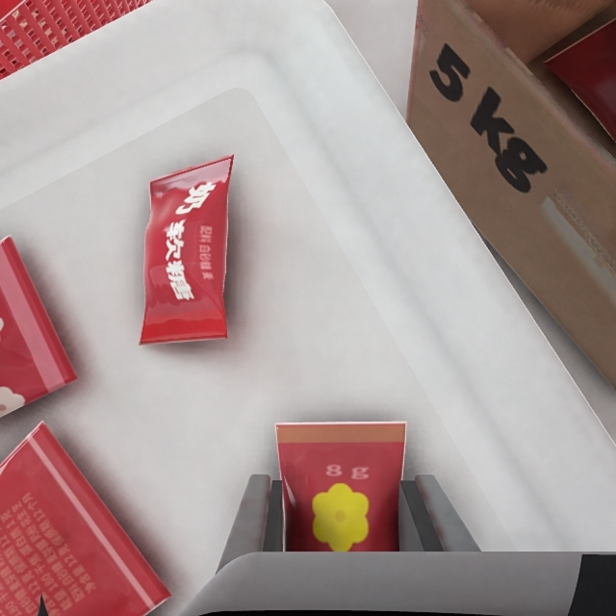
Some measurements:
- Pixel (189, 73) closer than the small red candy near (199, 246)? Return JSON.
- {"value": false}
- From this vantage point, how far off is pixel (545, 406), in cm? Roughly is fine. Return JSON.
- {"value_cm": 14}
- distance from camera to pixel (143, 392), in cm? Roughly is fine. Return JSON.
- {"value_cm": 15}
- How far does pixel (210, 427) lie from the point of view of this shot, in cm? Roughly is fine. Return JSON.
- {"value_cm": 15}
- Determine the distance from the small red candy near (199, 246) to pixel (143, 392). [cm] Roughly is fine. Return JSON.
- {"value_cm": 4}
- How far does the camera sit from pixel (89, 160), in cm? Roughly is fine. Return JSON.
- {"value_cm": 17}
